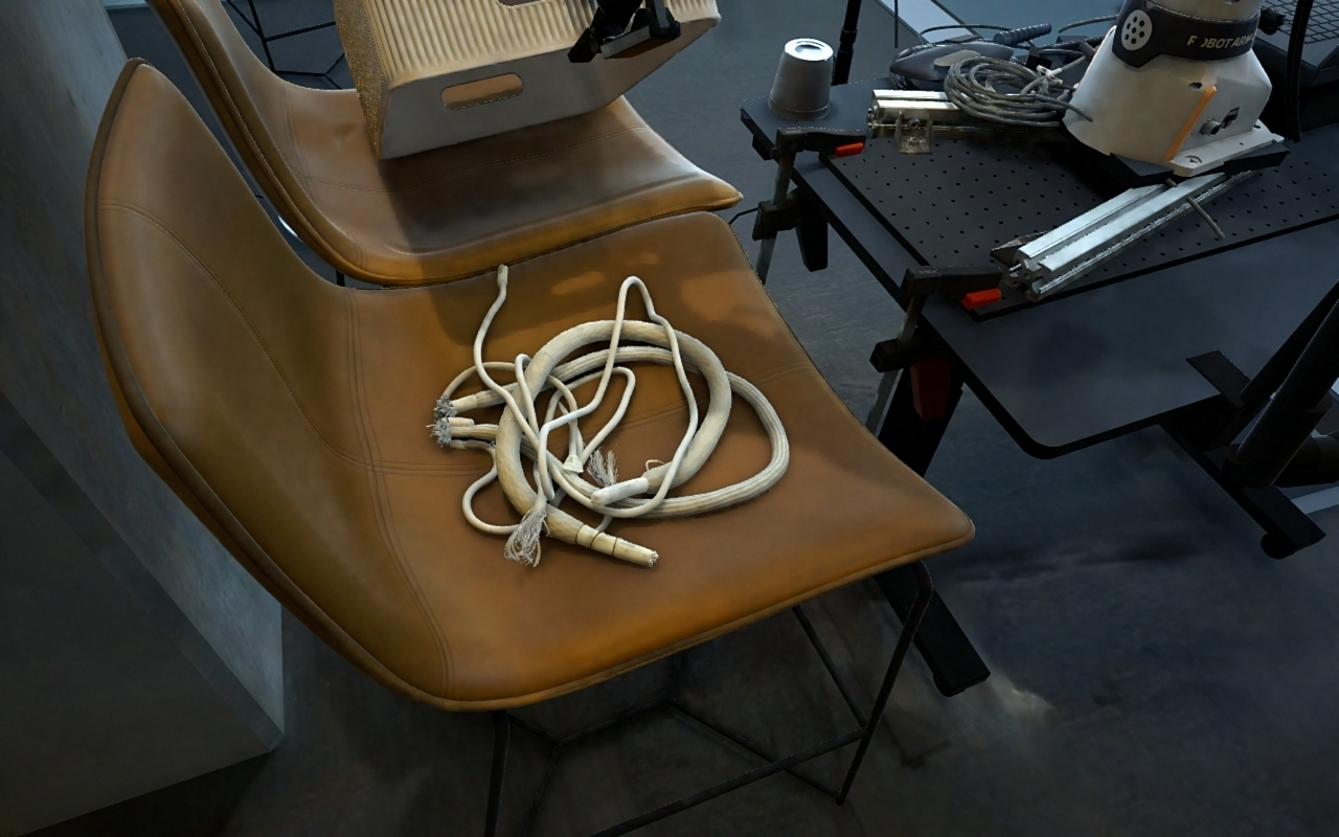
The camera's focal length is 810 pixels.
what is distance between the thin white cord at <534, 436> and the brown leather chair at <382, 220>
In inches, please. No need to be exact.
15 in
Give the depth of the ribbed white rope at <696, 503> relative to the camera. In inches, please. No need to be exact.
24 in
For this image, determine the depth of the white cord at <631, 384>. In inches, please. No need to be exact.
28 in
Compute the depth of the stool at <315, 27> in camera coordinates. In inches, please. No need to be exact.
81 in
